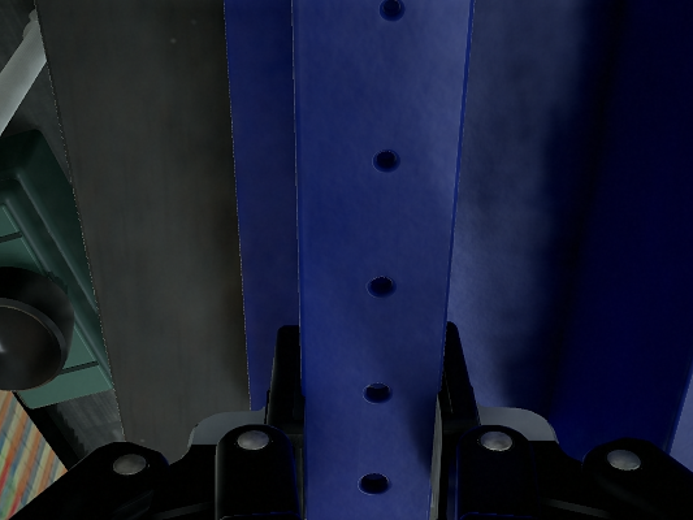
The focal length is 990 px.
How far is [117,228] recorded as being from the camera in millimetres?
259

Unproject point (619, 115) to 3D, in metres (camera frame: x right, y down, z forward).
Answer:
(0.057, -0.030, 0.208)

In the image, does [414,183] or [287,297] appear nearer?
[414,183]

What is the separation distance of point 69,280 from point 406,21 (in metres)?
1.20

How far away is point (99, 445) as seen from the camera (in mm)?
1653

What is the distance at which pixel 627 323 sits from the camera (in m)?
0.20

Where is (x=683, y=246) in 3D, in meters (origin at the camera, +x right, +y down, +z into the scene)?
(0.058, -0.002, 0.170)

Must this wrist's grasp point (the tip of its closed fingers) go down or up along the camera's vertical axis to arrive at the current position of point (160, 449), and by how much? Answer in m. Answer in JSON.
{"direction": "down", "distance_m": 0.038}

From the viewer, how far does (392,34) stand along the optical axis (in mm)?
131

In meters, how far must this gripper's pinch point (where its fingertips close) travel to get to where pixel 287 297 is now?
0.03

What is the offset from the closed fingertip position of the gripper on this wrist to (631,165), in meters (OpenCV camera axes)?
(0.053, -0.040, 0.000)

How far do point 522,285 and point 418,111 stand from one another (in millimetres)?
119

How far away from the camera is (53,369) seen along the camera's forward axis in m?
1.23

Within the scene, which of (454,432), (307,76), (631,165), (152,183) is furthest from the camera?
(152,183)

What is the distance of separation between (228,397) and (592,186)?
0.13 m

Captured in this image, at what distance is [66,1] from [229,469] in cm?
12.6

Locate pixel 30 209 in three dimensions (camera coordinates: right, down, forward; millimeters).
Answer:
(-390, -62, 1215)

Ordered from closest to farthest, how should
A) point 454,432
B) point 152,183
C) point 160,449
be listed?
point 454,432, point 152,183, point 160,449

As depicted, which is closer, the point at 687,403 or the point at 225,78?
the point at 687,403

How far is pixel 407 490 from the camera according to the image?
18.3cm

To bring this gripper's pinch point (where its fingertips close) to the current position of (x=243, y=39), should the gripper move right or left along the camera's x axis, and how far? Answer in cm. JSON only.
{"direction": "left", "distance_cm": 2.3}

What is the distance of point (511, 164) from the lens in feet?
0.75

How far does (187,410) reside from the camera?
0.979 ft

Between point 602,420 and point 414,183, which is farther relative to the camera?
point 602,420

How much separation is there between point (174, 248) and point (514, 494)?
0.14 metres

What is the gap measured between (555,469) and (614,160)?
0.08 meters

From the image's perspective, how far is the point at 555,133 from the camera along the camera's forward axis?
0.733ft
